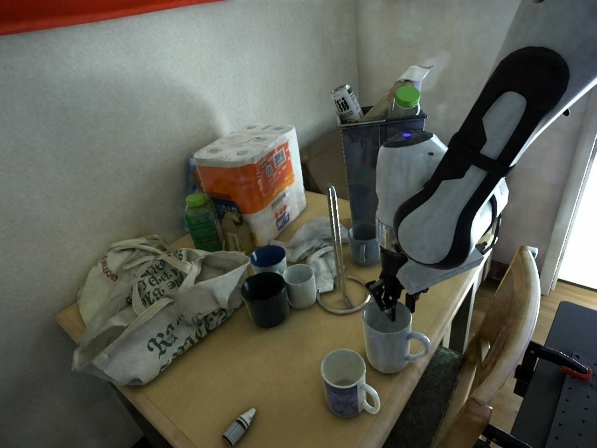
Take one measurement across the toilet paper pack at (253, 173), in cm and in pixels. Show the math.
Real span: about 39.8 cm
Endpoints: (239, 127), (273, 239)
Span in pixels = sqrt((273 - 239)^2 + (239 - 127)^2) = 117 px
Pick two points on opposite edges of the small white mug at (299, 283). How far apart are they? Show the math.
Real span: about 10.9 cm
Endpoints: (294, 264), (307, 307)
Span in pixels = sqrt((307 - 294)^2 + (307 - 264)^2) = 45 px
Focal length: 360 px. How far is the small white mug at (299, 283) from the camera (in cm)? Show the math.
Distance = focal length * real span / span in pixels = 360 * 10.9 / 45 = 87.2 cm
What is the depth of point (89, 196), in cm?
100.7
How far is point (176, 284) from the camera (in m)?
0.889
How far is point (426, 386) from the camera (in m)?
0.987
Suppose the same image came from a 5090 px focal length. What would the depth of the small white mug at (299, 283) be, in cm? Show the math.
Distance = focal length * real span / span in pixels = 5090 * 10.9 / 45 = 1232.9 cm
